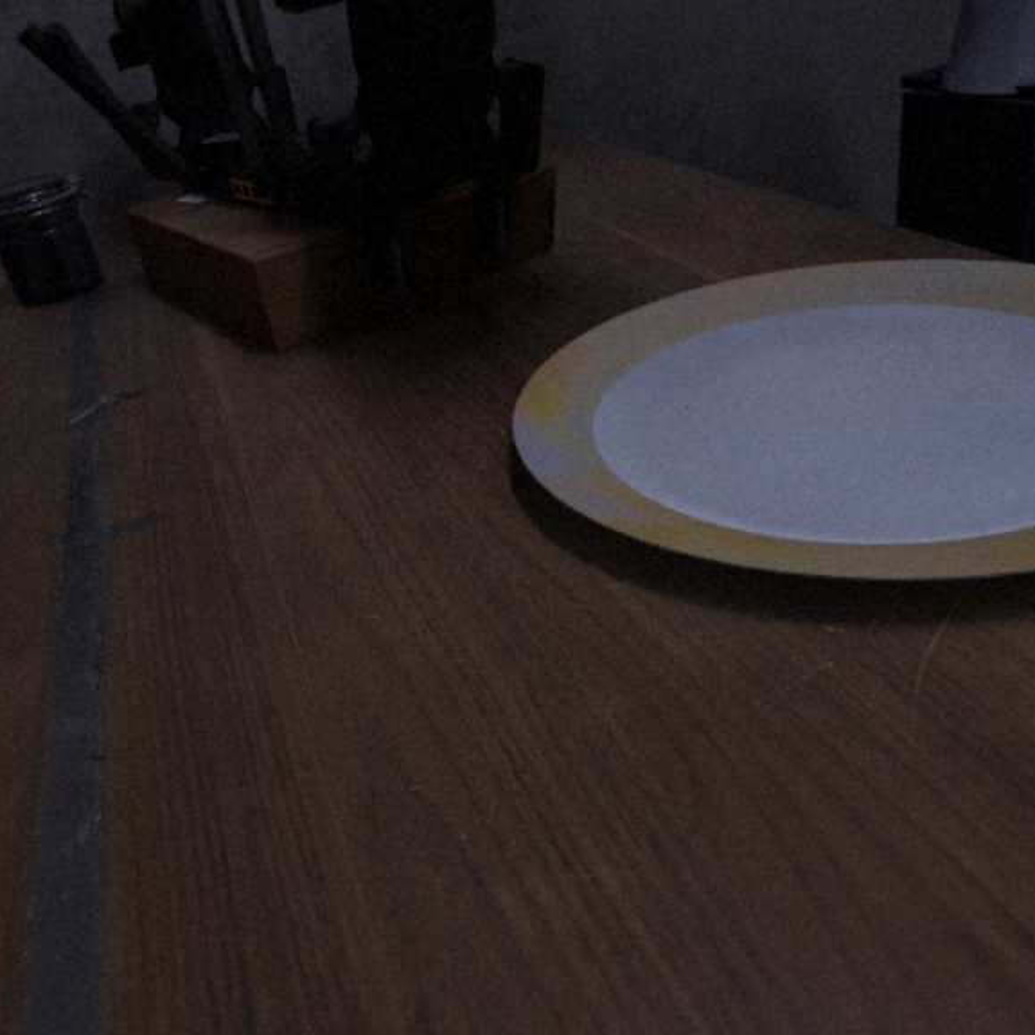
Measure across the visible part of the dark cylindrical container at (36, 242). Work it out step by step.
True size ≈ 10.6 cm
Edge pixels: (21, 179), (52, 303)
Size in pixels = √((52 − 21)² + (303 − 179)²) = 128 px
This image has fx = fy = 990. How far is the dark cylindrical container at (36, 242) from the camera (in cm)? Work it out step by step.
Distance = focal length × true size / size in pixels = 990 × 10.6 / 128 = 82.0 cm
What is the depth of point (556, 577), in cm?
33.7
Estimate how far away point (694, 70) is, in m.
1.220
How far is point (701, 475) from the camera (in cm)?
37.0
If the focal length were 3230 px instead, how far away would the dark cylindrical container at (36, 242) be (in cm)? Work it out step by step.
Distance = focal length × true size / size in pixels = 3230 × 10.6 / 128 = 267.5 cm
